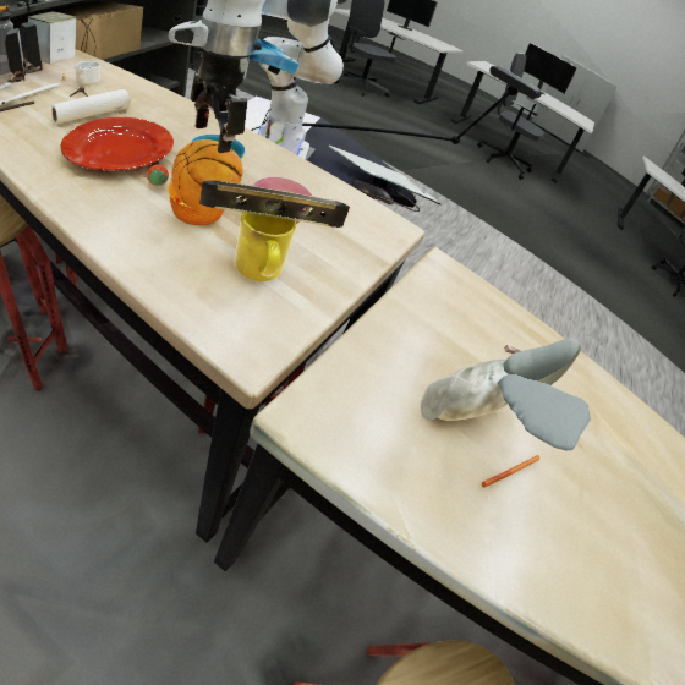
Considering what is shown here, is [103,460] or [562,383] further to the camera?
[103,460]

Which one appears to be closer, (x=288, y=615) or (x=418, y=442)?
(x=418, y=442)

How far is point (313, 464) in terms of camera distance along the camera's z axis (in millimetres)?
546

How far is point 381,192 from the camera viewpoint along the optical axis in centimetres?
139.7

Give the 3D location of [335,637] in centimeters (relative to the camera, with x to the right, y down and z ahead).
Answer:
(0.4, 93.3, 121.2)

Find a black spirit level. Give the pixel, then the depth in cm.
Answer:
(219, 192), 62.4 cm

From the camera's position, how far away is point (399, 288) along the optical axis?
821 mm

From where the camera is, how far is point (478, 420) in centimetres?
67.6

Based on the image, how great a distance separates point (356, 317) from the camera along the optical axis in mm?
1159

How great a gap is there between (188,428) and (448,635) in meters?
1.18

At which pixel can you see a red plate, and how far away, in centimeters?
[111, 148], 83.2 centimeters

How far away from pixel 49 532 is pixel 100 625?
340 millimetres

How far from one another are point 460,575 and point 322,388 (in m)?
0.32

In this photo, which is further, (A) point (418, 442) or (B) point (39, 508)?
(B) point (39, 508)

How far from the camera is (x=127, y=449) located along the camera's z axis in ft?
4.57

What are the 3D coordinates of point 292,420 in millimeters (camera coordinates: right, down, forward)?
(-63, 101, 577)

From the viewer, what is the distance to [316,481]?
548mm

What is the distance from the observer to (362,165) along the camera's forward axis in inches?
56.56

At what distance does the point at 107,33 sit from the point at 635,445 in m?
2.64
